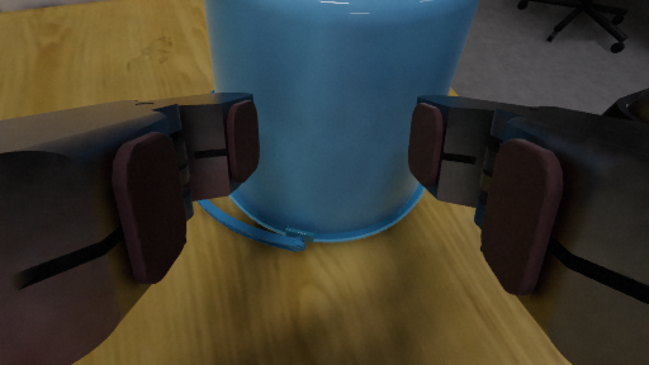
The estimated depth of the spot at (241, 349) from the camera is 20.5 centimetres.
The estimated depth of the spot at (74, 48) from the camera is 36.5 centimetres.
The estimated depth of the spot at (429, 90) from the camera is 17.1 centimetres.
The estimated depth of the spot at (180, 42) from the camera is 38.6 centimetres.
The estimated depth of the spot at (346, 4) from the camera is 12.6 centimetres.
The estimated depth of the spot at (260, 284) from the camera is 22.9 centimetres.
